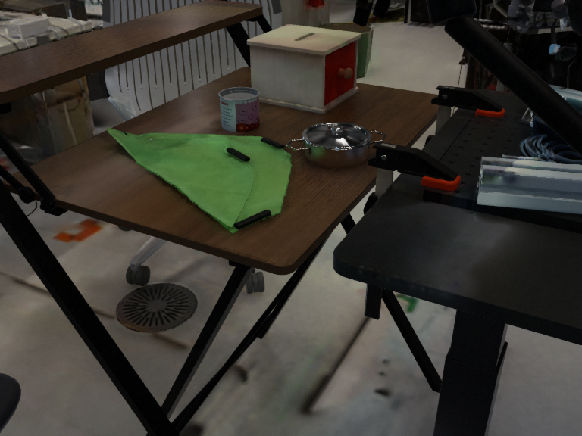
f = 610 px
- depth of the wooden box seen at (313, 66)
(Unit: metres) Digits only.
= 1.013
- Quick one: depth of the can seen at (242, 113) in metres? Digits only.
= 0.953
- Depth to the pot seen at (348, 160), please. (Unit: metres) Digits only.
= 0.841
- Looking at this photo, is the spot at pixel (360, 105) farther from the camera than the green cloth seen at (199, 166)? (yes/no)
= yes
- distance from camera to the silver lid seen at (344, 135) in metres? Digits only.
= 0.862
- Could you estimate how far the spot at pixel (91, 320) is from the camera in metres? Digits only.
= 0.836
- the spot at pixel (559, 109) or the spot at pixel (144, 423) nearer to camera
= spot at pixel (559, 109)
